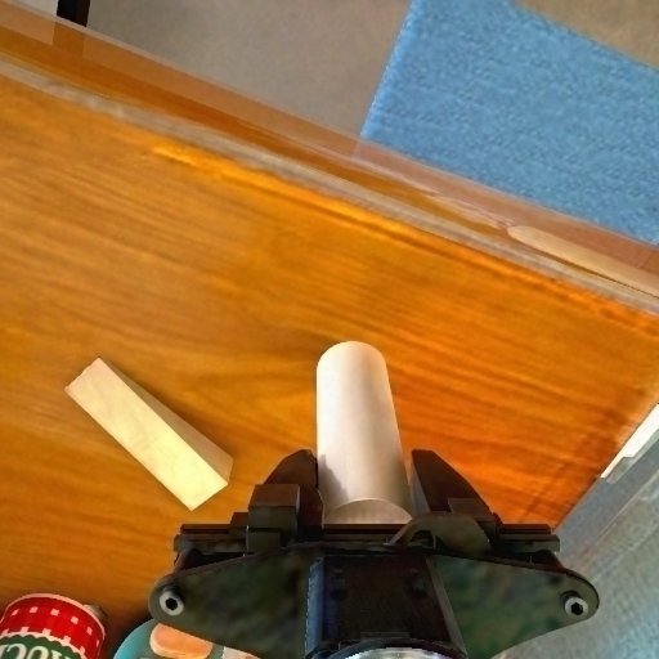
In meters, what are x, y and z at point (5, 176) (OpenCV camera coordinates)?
(-0.137, -0.064, 0.247)

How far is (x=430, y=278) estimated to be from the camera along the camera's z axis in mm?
269

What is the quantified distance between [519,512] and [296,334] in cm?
17.5

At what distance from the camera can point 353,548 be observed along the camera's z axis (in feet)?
0.435

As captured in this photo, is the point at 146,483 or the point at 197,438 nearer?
the point at 197,438

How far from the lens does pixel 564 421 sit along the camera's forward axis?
310 mm

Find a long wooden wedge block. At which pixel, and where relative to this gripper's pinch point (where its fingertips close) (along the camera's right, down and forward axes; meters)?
[130, 418], offset (-0.113, -0.008, 0.101)

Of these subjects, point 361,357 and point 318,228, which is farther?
point 318,228

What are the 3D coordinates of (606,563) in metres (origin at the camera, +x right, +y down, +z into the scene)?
(0.234, 0.197, 0.493)

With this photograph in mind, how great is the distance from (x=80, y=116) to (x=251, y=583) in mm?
194

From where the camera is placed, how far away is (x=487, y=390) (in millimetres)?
300

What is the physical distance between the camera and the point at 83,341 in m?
0.286

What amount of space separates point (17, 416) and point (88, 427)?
0.120 feet

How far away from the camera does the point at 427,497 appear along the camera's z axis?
16.1 centimetres

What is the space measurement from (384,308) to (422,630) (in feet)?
0.601

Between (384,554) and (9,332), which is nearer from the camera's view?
(384,554)

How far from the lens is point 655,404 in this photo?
30.4 cm

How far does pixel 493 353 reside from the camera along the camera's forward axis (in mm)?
289
